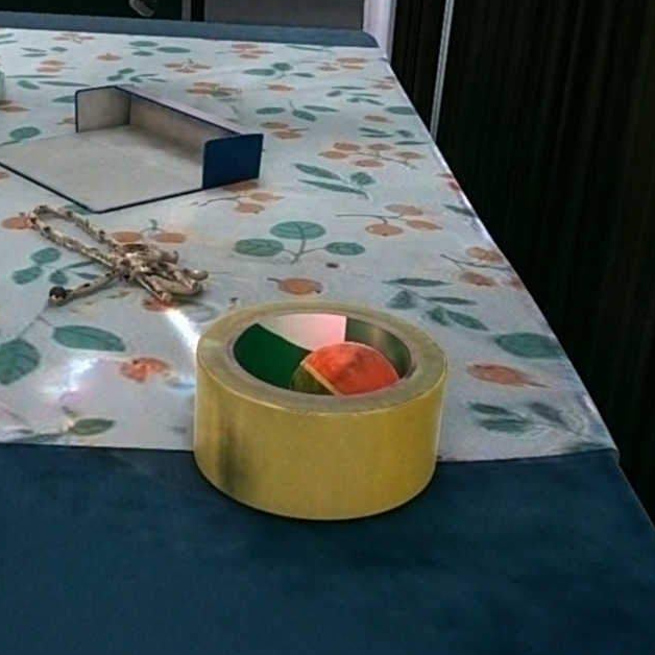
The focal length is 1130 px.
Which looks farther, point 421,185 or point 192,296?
point 421,185

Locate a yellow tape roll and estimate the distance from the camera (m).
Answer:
[289,437], 0.427 m

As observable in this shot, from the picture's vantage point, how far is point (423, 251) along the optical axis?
27.96 inches

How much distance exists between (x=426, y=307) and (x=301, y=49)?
68.1cm

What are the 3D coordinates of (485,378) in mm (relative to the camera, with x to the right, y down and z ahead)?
(78, 25, 561)

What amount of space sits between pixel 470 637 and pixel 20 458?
20.0 centimetres

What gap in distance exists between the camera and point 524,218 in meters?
1.214

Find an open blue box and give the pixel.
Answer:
(156, 144)

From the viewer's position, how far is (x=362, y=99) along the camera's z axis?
1.054 metres

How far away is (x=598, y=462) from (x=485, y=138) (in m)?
0.811

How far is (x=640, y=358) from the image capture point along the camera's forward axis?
42.20 inches

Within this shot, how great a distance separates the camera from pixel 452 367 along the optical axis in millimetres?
568

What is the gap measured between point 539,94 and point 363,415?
0.812m

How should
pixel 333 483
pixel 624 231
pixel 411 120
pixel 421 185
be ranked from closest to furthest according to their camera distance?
pixel 333 483 < pixel 421 185 < pixel 411 120 < pixel 624 231

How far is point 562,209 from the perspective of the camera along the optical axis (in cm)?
115.1

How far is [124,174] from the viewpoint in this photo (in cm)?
79.8

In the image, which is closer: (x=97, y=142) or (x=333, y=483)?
(x=333, y=483)

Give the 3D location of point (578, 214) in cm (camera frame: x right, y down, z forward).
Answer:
(25.2, -11.4, 113.0)

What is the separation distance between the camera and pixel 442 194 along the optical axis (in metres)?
0.816
